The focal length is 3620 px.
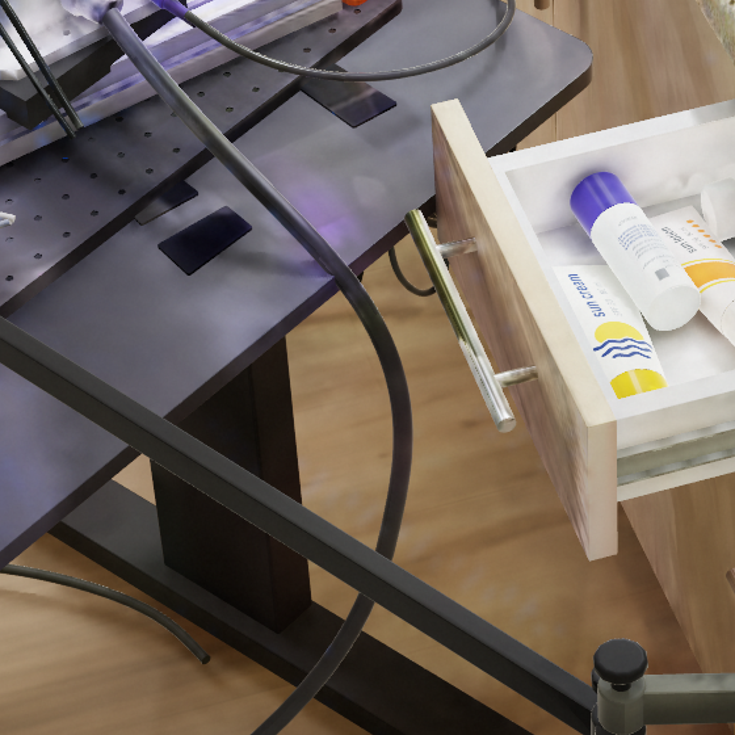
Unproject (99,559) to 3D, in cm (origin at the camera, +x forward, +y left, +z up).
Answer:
(303.1, 22.4, -16.1)

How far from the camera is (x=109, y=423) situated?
1.937 metres

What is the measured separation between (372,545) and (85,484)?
94.1 centimetres

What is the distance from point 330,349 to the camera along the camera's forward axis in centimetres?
325.2

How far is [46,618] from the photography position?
3038mm

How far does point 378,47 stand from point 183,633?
0.721 metres

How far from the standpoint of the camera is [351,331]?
326.8 centimetres

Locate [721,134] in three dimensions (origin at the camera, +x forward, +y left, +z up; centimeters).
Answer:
(229.6, -22.4, 14.8)

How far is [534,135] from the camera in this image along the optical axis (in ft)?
9.739

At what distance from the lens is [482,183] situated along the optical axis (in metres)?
2.211

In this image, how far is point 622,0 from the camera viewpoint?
8.537 feet

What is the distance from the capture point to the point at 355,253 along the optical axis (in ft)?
7.489

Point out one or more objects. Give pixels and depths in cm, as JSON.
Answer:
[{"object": "small white container", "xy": [729, 218], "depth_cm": 227.0}, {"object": "white bottle", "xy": [670, 284], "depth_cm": 220.5}]

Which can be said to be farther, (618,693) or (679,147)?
(679,147)

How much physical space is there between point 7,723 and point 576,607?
48.1cm

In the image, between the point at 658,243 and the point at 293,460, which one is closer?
the point at 658,243

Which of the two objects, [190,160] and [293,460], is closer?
[190,160]

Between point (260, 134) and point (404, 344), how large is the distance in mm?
897
